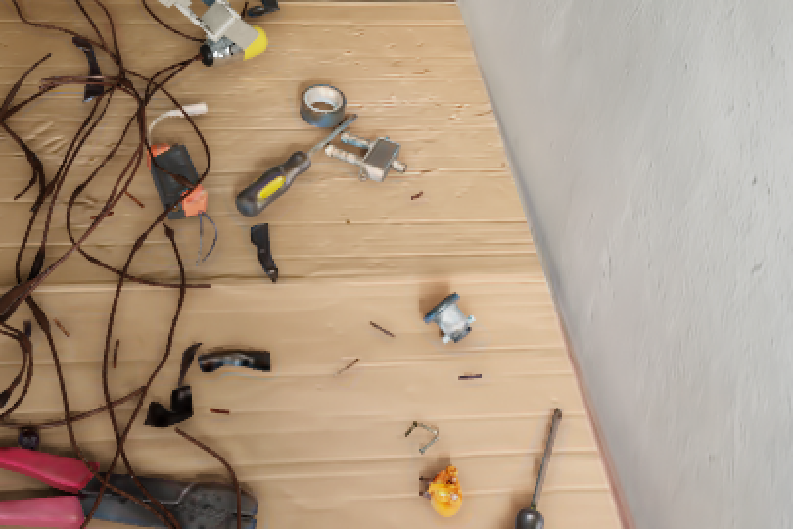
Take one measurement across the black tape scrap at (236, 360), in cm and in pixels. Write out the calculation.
True size ≈ 5.3 cm
Opposite edges: (198, 360), (269, 360)
Apparent size = 269 − 198 = 71 px
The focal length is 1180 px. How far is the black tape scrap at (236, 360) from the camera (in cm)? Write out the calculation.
Distance from the camera = focal length × true size ÷ apparent size = 1180 × 5.3 ÷ 71 = 88.1 cm
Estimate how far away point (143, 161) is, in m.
1.021
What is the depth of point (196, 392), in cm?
86.0
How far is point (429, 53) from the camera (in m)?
1.164
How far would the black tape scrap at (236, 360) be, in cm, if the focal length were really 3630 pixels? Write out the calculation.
Distance from the camera = focal length × true size ÷ apparent size = 3630 × 5.3 ÷ 71 = 271.0 cm
